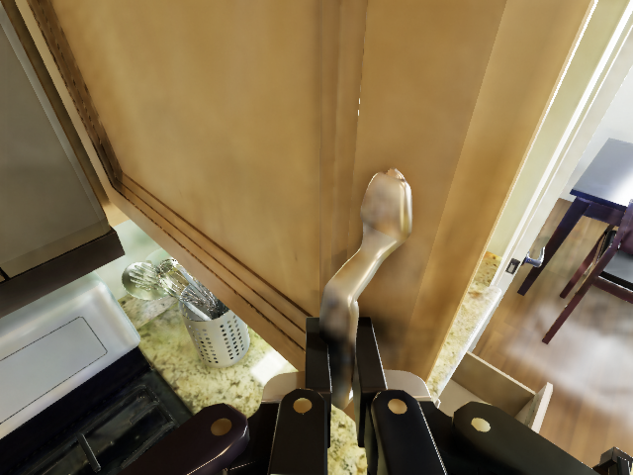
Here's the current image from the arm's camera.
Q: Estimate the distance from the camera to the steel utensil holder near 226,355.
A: approximately 0.717 m
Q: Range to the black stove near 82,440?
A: approximately 0.613 m
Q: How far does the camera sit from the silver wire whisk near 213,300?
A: approximately 0.697 m
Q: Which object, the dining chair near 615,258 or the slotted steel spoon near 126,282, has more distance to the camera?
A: the dining chair
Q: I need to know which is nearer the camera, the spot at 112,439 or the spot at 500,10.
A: the spot at 500,10
